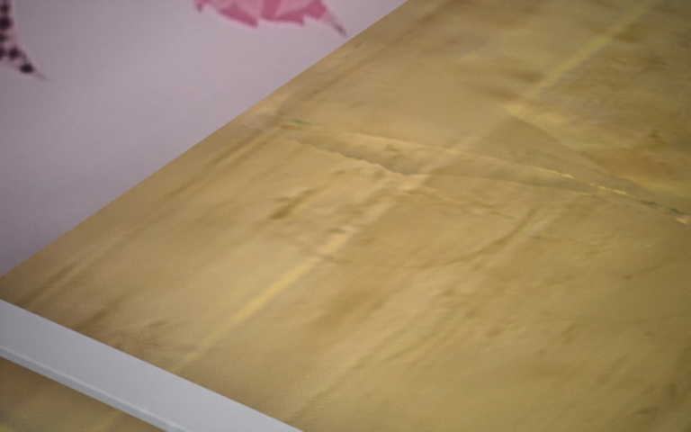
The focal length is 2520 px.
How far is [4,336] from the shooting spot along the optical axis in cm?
51.5

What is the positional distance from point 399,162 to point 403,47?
5.7 centimetres

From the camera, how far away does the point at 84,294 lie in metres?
0.569

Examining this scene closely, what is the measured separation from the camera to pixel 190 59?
798 millimetres

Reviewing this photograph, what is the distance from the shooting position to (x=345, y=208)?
59.4 centimetres

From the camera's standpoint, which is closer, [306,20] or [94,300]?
[94,300]

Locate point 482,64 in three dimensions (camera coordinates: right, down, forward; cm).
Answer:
(3.5, -3.9, 64.7)

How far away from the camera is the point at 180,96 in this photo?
80.5cm

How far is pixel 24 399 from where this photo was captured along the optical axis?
537mm

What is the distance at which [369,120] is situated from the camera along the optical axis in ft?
2.057

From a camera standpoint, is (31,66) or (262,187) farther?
(31,66)

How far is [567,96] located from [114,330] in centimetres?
14.2

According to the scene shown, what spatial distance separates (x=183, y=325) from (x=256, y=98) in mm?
264

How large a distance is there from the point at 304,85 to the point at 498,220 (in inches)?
3.18

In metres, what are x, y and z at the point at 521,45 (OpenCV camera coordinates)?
(0.046, -0.044, 0.655)

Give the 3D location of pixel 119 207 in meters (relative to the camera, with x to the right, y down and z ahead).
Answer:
(-0.054, -0.002, 0.599)

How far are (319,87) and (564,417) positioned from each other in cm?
15.0

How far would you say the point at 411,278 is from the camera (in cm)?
56.8

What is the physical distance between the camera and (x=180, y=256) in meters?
0.580

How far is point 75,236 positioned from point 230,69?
0.223 meters

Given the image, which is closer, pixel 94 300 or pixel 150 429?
pixel 150 429

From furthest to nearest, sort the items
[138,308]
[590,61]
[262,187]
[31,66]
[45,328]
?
[31,66]
[590,61]
[262,187]
[138,308]
[45,328]

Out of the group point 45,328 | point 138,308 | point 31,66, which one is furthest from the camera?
point 31,66
